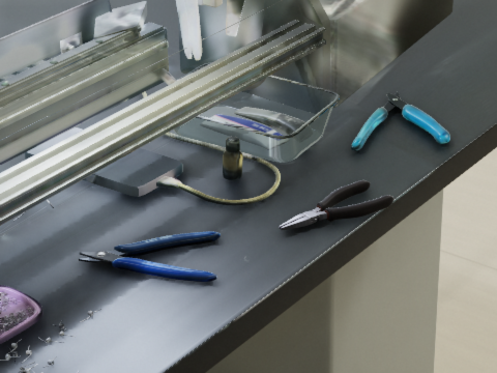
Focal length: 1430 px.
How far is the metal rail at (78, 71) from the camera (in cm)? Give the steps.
Real size ≈ 3.9 cm
Endpoints: (68, 50), (86, 86)
Apparent size = √((86 - 68)² + (86 - 50)²) = 40 px
Depth = focal length × real size / apparent size = 1430 × 3.9 / 40 = 139.4 cm
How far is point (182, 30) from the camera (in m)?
1.353
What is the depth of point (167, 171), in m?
1.429
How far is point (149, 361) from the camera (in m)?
1.166
